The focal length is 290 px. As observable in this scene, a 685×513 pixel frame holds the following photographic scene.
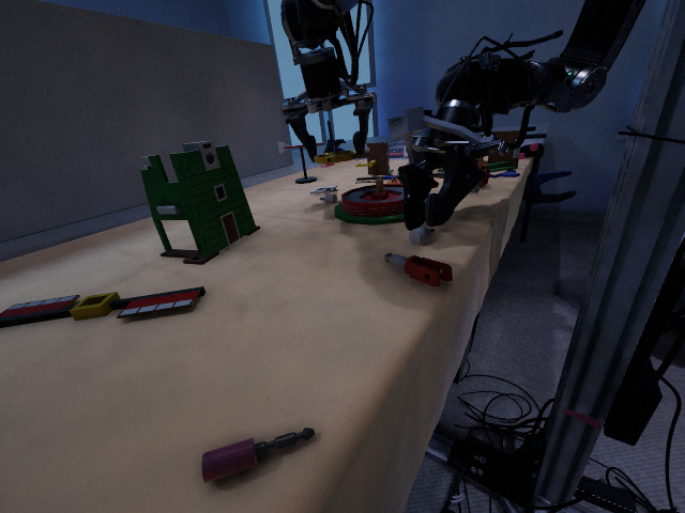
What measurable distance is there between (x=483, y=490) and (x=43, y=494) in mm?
891

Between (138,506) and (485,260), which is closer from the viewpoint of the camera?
(138,506)

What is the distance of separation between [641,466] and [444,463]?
1.589 ft

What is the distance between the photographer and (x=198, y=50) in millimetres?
888

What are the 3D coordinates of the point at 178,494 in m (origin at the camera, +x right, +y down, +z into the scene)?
(-0.080, 0.115, 0.139)

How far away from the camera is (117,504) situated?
0.452 feet

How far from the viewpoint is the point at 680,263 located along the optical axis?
34.0 cm

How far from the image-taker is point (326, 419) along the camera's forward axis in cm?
16.6

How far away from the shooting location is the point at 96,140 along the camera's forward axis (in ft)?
2.344

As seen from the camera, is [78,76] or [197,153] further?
[78,76]

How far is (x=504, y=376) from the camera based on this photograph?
1.005m

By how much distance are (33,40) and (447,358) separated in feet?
3.270

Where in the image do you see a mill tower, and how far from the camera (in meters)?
[227,220], 0.427 meters

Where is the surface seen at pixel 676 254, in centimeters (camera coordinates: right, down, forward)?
(39.1, -0.2, 33.5)

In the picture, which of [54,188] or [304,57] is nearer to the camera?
[304,57]

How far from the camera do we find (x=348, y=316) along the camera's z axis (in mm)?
250

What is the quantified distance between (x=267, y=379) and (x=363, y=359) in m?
0.068

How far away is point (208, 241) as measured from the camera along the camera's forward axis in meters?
0.394

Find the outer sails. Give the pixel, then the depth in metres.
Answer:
(23, 316), 0.296 metres
